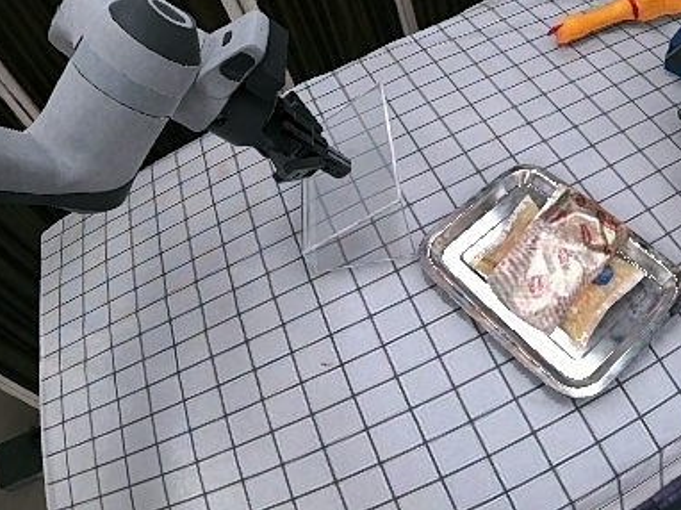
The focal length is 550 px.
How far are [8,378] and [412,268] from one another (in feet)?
3.253

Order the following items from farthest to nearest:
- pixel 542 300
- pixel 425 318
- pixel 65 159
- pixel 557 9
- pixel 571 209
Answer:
pixel 557 9 > pixel 425 318 > pixel 571 209 > pixel 542 300 > pixel 65 159

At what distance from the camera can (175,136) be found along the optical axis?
1.248m

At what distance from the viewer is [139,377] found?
63.8 centimetres

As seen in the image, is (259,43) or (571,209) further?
(571,209)

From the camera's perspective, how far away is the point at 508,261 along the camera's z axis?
51.3cm

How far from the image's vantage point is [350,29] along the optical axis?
1.332m

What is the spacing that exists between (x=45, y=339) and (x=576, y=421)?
704 mm

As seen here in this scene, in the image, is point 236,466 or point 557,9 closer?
point 236,466

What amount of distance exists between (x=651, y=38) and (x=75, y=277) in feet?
3.092

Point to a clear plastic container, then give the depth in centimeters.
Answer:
[353,234], 58.4 centimeters

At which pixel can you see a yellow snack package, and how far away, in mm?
(592,307), 490 mm

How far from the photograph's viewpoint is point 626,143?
0.599m

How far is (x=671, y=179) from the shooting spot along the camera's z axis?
1.815 feet

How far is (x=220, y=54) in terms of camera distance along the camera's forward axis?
1.498ft

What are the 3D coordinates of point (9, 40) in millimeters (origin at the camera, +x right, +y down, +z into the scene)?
(-692, -427, 931)

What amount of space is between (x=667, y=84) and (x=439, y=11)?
948 millimetres

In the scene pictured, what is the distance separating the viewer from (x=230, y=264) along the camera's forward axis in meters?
0.688

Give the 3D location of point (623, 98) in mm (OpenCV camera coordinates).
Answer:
(372, -205, 637)
